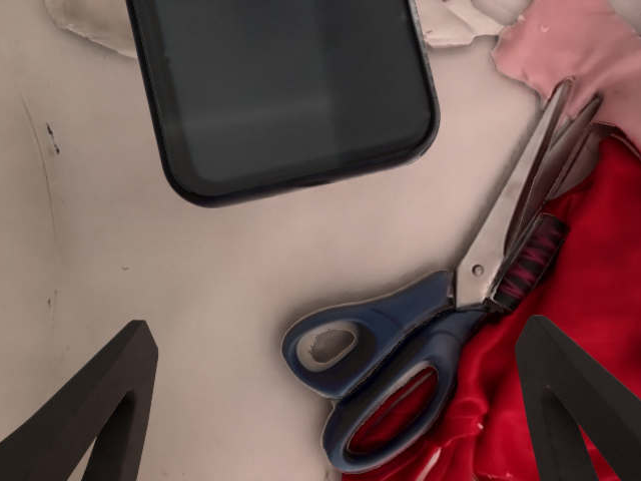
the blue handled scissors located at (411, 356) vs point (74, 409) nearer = Point (74, 409)
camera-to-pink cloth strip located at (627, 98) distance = 0.236 m
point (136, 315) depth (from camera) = 0.260 m
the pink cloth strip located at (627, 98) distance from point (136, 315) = 0.287 m
